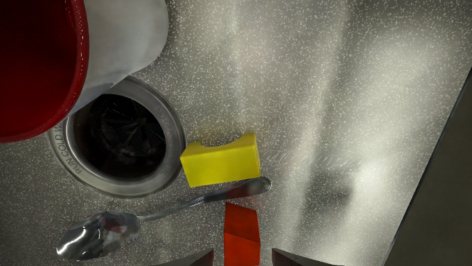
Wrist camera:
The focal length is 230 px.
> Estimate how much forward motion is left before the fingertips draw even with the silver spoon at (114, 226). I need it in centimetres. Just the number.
4.0
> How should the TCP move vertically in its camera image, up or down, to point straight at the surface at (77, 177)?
up
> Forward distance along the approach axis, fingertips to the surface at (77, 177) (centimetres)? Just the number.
2.2
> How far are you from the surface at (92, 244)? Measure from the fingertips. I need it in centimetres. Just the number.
15.8
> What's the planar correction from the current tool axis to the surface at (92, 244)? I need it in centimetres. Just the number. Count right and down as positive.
[-15.3, 1.2]
